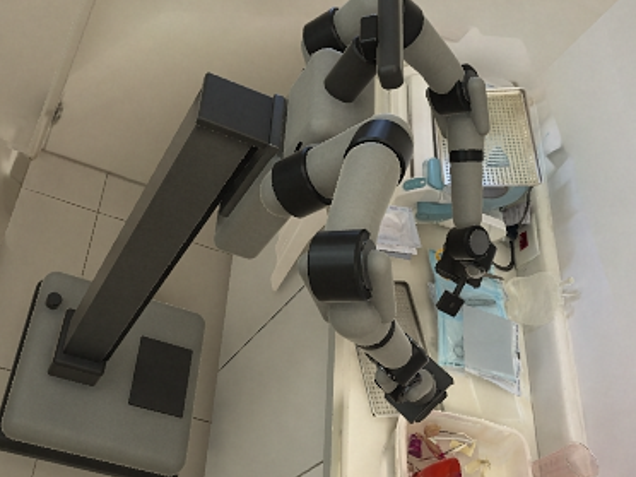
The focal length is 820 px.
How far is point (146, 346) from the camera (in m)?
2.203
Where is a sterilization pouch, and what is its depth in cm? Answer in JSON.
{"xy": [498, 365], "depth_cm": 176.8}
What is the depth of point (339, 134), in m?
1.208
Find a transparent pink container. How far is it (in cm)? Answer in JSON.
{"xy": [558, 467], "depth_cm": 153.7}
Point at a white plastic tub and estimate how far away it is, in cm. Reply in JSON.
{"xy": [508, 453], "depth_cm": 163.2}
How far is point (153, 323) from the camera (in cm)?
225.5
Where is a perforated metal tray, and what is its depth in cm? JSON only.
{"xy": [513, 89], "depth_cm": 197.8}
